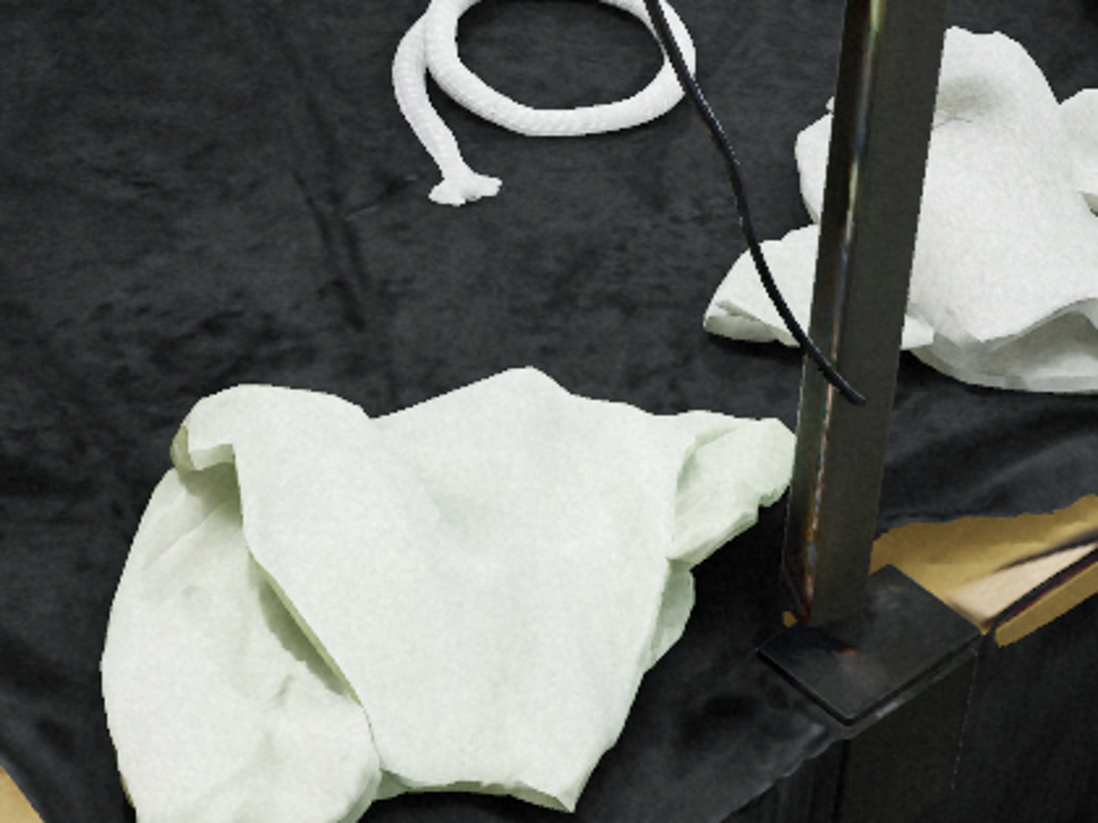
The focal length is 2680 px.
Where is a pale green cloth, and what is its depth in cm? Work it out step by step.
Location: (440, 633)
Edge pixels: (102, 662), (684, 624)
Apparent size = sqrt((684 - 102)^2 + (662 - 624)^2) = 583 px
True size: about 19.2 cm
Depth = focal length * true size / apparent size = 2680 * 19.2 / 583 = 88.3 cm
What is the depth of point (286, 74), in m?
1.159
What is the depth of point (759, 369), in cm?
101.7
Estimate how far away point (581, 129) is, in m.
1.124
